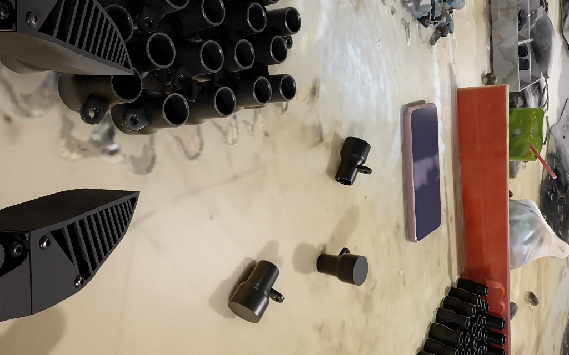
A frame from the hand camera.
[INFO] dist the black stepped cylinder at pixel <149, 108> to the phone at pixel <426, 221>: 43.9 cm
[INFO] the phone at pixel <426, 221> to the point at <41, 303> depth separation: 47.0 cm
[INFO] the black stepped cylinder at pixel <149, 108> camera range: 24.6 cm
